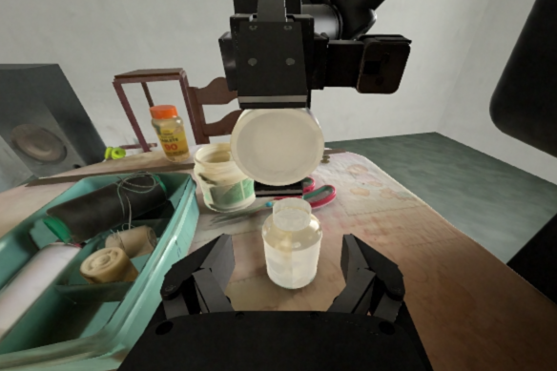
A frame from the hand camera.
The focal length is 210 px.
Which of the translucent bottle at (x=301, y=250) and pixel (x=188, y=213) has the smaller distance to the fingertips? Reply in plain English.

The answer is the translucent bottle at (x=301, y=250).

How far is the tan thread spool at (x=111, y=266) in front of your fingers, counting only the gripper's forward direction? Reply in plain English.

2.8 cm.

the move, not forward, that aims the claw at the tan thread spool at (x=111, y=266)? Reply in plain English.

Roughly 17.0 cm to the left and 4.3 cm down.

sideways offset the large black thread cone at (x=67, y=216) vs gripper
Reply in plain English.

Should be 22.5 cm to the left.

How far ahead of the fingertips, along the gripper's axis, is the beige thread spool at (x=138, y=242)? Reply in plain English.

7.5 cm from the fingertips.

From the wrist camera, does the beige thread spool at (x=138, y=242) show up left or right of the gripper? Reply in plain English.

Left, that's it.

Distance from the end of the fingers to pixel (x=398, y=46), please. Reply in plain English.

Pixel (x=398, y=46) is 19.9 cm away.

Check whether pixel (x=70, y=286) lies right of the TCP.

No

